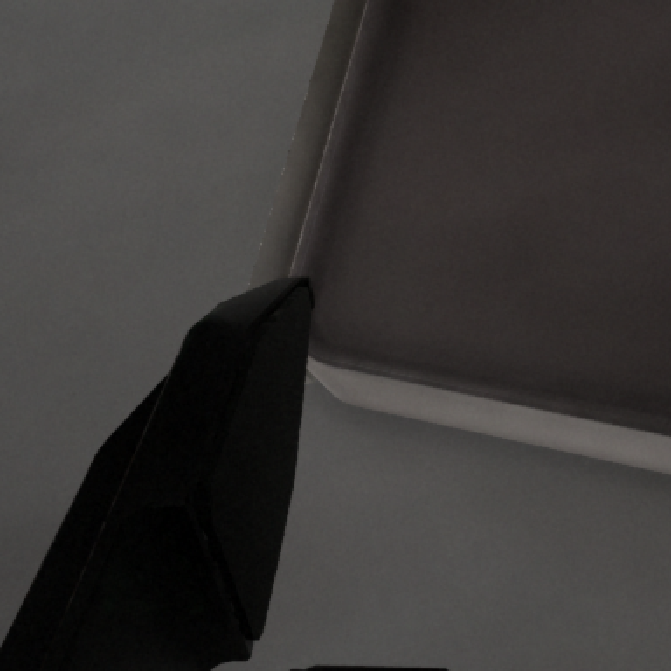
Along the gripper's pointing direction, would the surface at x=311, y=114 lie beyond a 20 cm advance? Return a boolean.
false
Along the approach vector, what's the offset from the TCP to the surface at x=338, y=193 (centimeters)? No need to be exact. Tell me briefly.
Around 7 cm to go.
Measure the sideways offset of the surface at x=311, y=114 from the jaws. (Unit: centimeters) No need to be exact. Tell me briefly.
Close to 5 cm to the left.
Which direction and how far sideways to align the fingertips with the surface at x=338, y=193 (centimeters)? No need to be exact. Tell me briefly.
About 4 cm to the left, I think.
